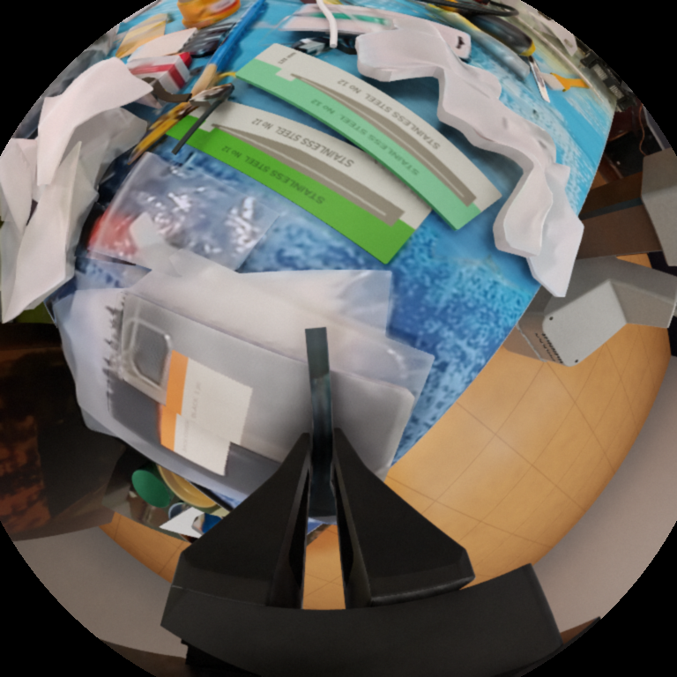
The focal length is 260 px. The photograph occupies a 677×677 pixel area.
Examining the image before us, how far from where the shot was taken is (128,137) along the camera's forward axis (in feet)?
0.329

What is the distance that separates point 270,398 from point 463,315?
10.6 cm

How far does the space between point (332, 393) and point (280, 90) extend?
16.3 centimetres

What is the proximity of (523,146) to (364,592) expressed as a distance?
190mm

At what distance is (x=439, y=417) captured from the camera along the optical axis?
13.9cm

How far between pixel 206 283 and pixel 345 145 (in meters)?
0.101

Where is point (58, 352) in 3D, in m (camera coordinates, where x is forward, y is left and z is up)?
(0.138, 0.245, -0.012)

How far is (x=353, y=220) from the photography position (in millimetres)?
120

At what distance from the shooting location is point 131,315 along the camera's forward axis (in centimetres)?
10.9

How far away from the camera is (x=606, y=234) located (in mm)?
314

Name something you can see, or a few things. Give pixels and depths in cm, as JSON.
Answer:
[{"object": "long blue rod", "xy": [208, 75], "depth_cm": 9.5}, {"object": "white tissues", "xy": [44, 277], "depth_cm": 9.1}, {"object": "crumpled white sheet", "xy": [547, 224], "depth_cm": 11.4}, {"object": "small plastic bag", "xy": [232, 219], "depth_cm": 11.7}]

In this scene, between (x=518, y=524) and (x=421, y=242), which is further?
(x=518, y=524)

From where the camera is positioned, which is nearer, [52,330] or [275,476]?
[275,476]

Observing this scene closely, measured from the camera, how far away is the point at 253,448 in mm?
115

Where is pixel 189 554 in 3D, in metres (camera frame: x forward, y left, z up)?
(0.032, 0.028, -0.041)

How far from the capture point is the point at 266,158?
113mm

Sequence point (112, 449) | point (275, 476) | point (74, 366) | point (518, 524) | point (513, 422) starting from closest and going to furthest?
point (275, 476), point (74, 366), point (112, 449), point (513, 422), point (518, 524)

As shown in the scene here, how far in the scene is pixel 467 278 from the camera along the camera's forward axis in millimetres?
127
